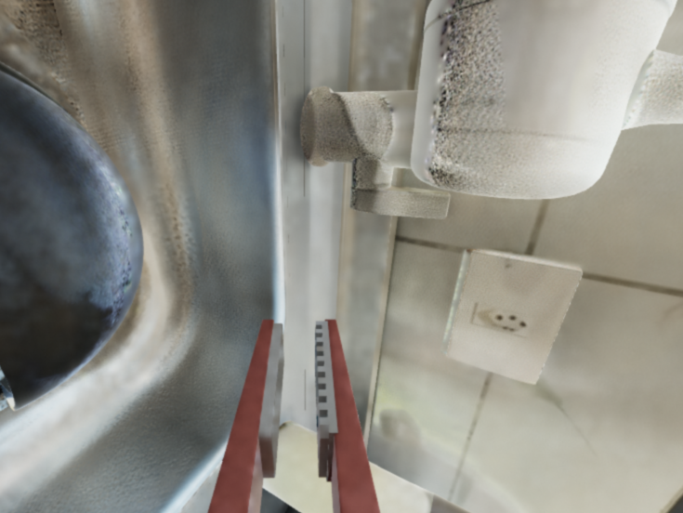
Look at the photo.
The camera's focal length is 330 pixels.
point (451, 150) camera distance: 168 mm.
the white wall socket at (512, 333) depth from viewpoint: 305 mm.
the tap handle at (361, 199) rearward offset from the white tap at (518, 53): 91 mm.
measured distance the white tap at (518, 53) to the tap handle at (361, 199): 116 mm.
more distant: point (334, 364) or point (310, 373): Point (310, 373).
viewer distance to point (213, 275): 268 mm.
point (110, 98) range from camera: 207 mm.
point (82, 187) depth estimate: 133 mm.
